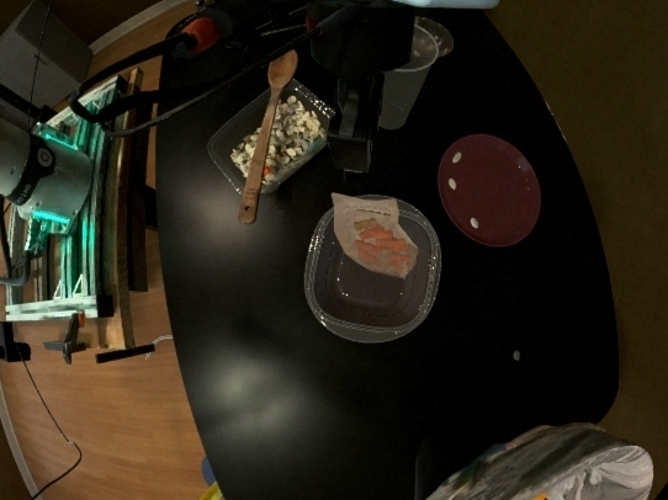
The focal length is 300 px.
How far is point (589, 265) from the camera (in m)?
0.367
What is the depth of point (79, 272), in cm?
42.2
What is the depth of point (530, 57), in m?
0.418
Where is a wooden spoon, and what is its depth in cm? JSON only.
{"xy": [282, 75], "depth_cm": 41.9}
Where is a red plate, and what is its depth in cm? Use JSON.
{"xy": [504, 209], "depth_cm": 40.5}
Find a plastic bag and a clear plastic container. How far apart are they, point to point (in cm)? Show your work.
Plastic bag: pixel (370, 227), depth ~ 34.9 cm
Clear plastic container: pixel (327, 285), depth ~ 40.2 cm
Gap across the image ~ 9.3 cm
Depth gap = 40.2 - 34.9 = 5.3 cm
Total distance = sqrt(gap across the image**2 + depth gap**2) = sqrt(9.3**2 + 5.3**2) = 10.7 cm
